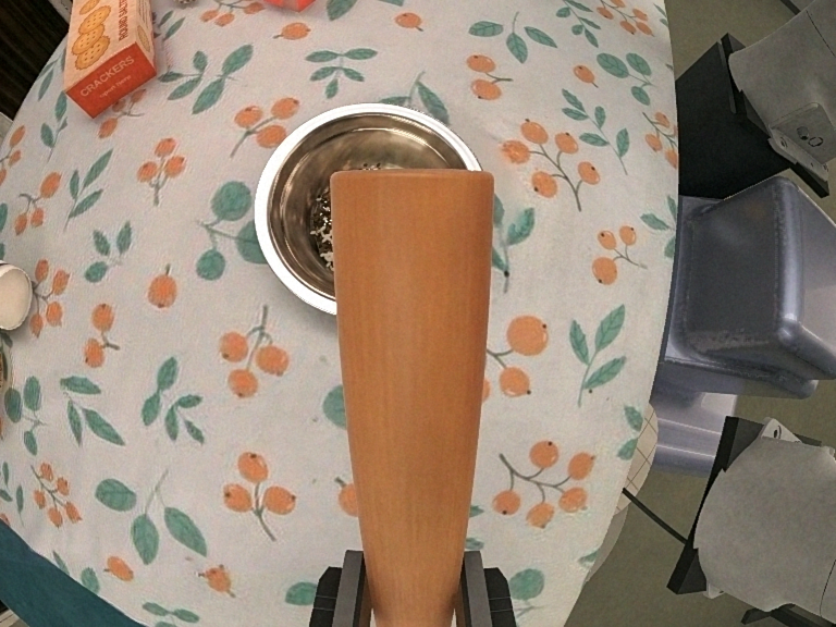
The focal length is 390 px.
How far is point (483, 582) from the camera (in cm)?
8.6
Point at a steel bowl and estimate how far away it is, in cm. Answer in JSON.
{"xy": [331, 147], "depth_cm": 22.6}
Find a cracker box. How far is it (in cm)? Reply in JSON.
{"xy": [90, 80], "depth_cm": 20.2}
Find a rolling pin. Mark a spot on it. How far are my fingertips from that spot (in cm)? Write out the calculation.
Where the fingertips would meet: pixel (413, 584), depth ≈ 9.6 cm
Rolling pin: pixel (420, 456), depth ≈ 6.0 cm
Ahead = object depth - fingertip depth = 6.0 - 9.6 = -3.6 cm
Right of the fingertips ≈ 0.2 cm
Down from the fingertips ≈ -5.7 cm
Straight-line distance = √(ahead² + right² + down²) = √((-3.6)² + 0.2² + (-5.7)²) = 6.7 cm
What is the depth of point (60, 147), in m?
0.236
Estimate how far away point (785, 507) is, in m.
0.173
